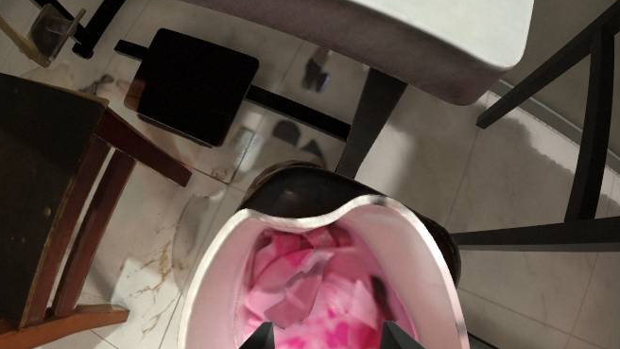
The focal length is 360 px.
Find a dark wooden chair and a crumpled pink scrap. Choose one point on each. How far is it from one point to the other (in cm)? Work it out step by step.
Dark wooden chair: at (46, 146), depth ≈ 45.9 cm
Crumpled pink scrap: at (296, 286), depth ≈ 30.6 cm
Offset across the image ≈ 43.6 cm
Depth offset = 45.9 − 30.6 = 15.3 cm
Straight-line distance = √(offset across the image² + depth offset²) = √(43.6² + 15.3²) = 46.2 cm
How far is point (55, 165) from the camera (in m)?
0.455
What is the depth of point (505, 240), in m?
0.516
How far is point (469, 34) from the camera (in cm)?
10.0
